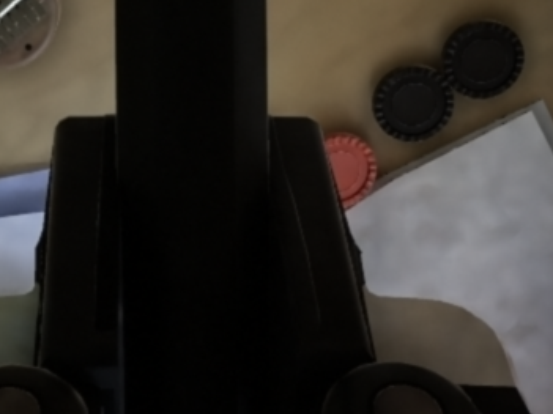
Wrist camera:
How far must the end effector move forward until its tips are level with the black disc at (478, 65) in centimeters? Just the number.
27.0
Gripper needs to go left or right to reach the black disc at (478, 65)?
right
